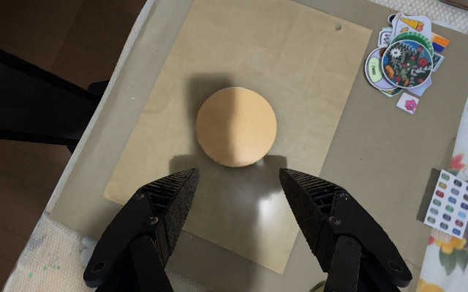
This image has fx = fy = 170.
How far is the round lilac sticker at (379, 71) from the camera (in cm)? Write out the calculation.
Actual size ~ 5.3 cm
Edge pixels: (375, 49), (383, 90)
Size in pixels = sqrt((383 - 375)**2 + (90 - 49)**2) = 42 px
Distance = focal length * actual size / size in pixels = 170 * 5.3 / 42 = 21.5 cm
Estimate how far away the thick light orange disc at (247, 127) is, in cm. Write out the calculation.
Actual size ~ 9.3 cm
Edge pixels: (195, 127), (277, 127)
Size in pixels = 277 - 195 = 82 px
Distance = focal length * actual size / size in pixels = 170 * 9.3 / 82 = 19.3 cm
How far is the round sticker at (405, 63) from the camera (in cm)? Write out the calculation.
Actual size ~ 6.1 cm
Edge pixels: (381, 63), (432, 63)
Size in pixels = 432 - 381 = 51 px
Distance = focal length * actual size / size in pixels = 170 * 6.1 / 51 = 20.3 cm
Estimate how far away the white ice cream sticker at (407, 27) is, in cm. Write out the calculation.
Actual size ~ 4.8 cm
Edge pixels: (392, 27), (431, 27)
Size in pixels = 431 - 392 = 39 px
Distance = focal length * actual size / size in pixels = 170 * 4.8 / 39 = 20.9 cm
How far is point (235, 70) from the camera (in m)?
0.220
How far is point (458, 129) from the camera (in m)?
0.215
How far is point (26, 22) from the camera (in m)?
1.063
